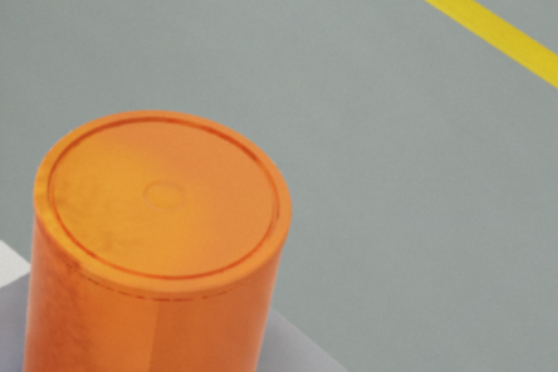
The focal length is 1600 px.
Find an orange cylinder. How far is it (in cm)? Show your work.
Position in the image: (111, 224)
Opposite edges: (32, 237), (281, 252)
Apparent size = sqrt((281 - 32)^2 + (252 - 237)^2) = 249 px
Actual size: about 4.3 cm
Depth = focal length * actual size / apparent size = 1600 * 4.3 / 249 = 27.6 cm
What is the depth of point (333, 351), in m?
1.469
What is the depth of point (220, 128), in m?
0.301
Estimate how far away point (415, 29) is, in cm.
186.0
